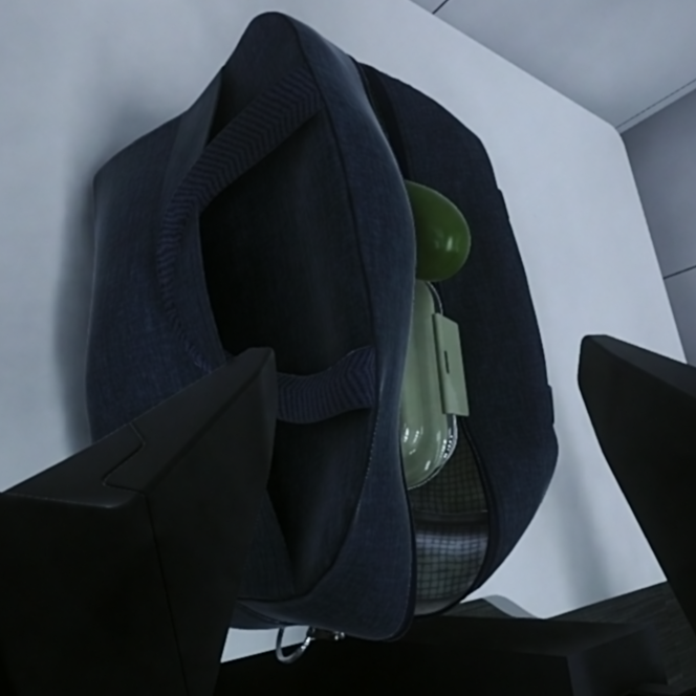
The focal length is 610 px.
Measured from the fingertips, the green cucumber is 14 centimetres away.
In the photo, the surface at (339,266) is found to the left of the gripper.
Along the gripper's pointing direction, the surface at (330,225) lies ahead of the fingertips by 11 centimetres.
I need to move sideways to line up with the surface at (330,225), and the move is 2 centimetres to the left.
